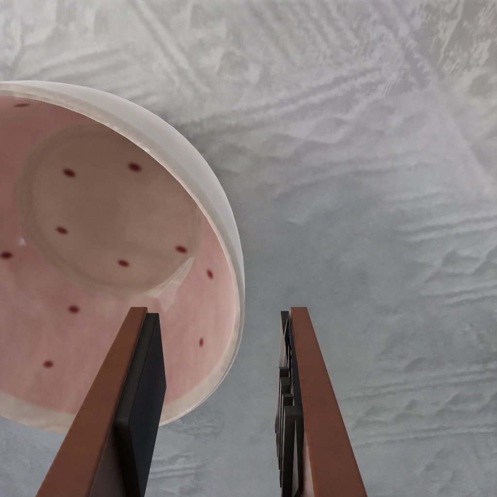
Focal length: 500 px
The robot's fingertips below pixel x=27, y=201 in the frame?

yep

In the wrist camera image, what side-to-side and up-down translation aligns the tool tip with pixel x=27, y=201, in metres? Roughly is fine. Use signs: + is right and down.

(-0.08, -0.01)

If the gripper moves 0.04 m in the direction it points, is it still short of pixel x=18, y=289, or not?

yep

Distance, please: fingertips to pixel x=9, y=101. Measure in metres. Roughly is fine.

0.10

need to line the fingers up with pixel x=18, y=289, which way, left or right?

left

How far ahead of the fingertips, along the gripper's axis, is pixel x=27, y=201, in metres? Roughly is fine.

0.08

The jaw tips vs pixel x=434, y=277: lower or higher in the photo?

lower

